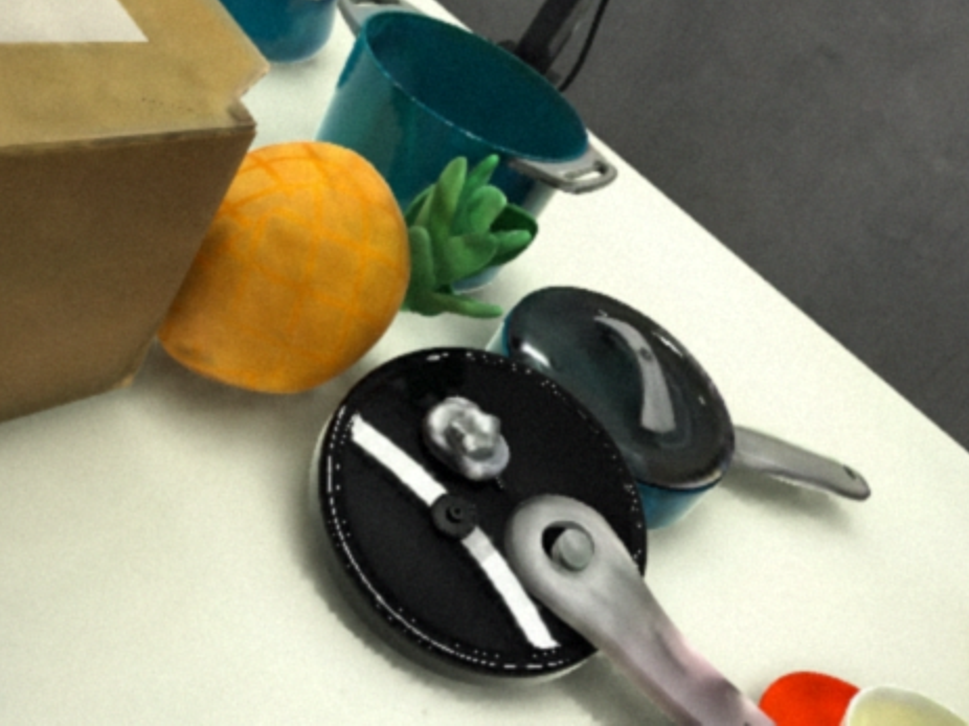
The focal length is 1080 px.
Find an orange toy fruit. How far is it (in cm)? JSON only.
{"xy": [283, 220], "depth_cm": 34.1}
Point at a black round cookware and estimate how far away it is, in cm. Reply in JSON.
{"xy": [453, 501], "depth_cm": 35.2}
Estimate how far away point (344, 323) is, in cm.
35.7
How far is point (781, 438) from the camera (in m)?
0.510
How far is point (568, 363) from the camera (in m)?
0.458
